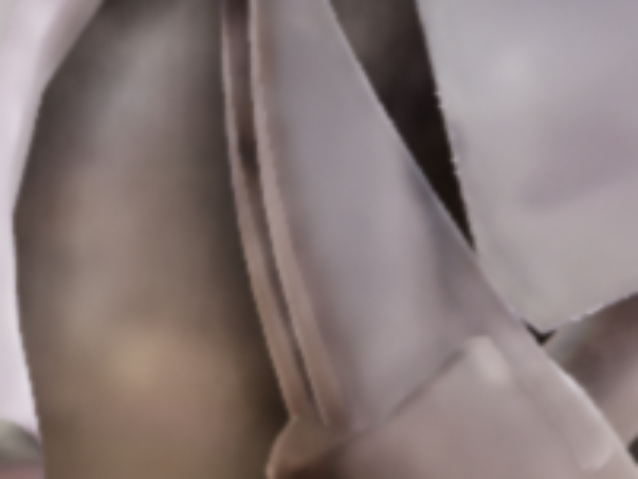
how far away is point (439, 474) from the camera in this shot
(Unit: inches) around 8.5 inches
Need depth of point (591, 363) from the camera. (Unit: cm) around 23.8 centimeters
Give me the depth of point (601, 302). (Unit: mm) around 229 millimeters
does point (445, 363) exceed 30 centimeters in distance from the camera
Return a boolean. false
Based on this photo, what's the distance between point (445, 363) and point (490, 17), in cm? around 4.2 centimeters
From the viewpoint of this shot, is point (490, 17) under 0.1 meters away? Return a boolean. false
